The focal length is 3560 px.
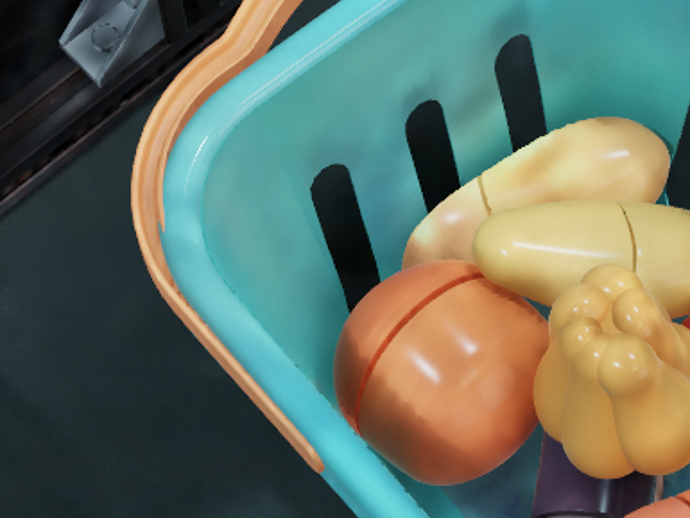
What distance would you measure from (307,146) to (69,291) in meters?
0.125

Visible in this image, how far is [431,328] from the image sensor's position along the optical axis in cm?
95.3

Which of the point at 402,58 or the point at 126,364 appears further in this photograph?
the point at 126,364

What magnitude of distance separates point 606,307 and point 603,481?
61 millimetres

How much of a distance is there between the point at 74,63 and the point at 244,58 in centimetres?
13.9

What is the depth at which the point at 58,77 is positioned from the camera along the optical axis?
104.4 centimetres

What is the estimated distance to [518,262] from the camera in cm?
95.8

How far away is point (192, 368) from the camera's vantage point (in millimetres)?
1021

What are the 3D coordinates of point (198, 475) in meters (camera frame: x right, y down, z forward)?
(-0.042, 0.061, 1.007)

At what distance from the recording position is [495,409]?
955mm

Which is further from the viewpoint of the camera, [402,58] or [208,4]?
[208,4]

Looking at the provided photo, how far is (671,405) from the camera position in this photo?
92.8 centimetres

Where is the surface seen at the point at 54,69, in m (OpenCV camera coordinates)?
(-0.085, -0.056, 1.045)

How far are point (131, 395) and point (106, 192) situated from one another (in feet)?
0.216

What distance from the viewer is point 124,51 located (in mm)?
1033

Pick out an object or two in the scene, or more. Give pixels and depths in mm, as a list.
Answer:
- yellow orange toy vegetable [637, 362]: 913 mm
- orange fruit [380, 307]: 960 mm

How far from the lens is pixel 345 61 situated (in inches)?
36.46
